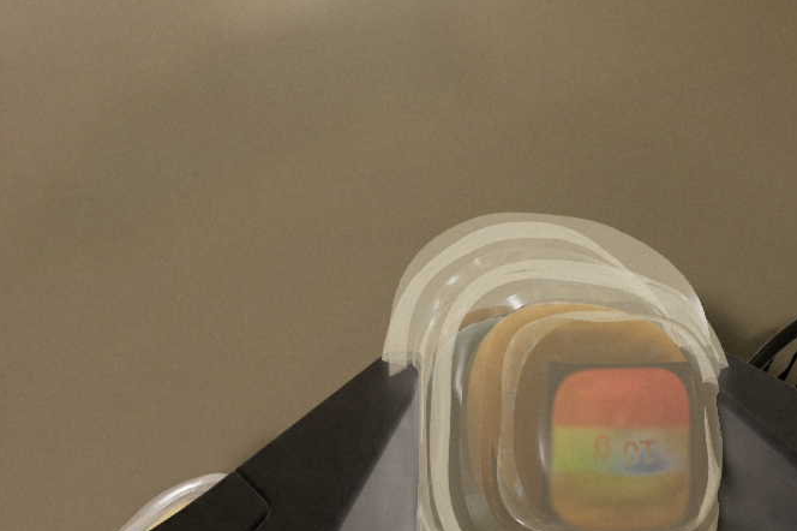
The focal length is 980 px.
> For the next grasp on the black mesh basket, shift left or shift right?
Right.
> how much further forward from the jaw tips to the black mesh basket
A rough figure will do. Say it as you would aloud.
Seven centimetres.
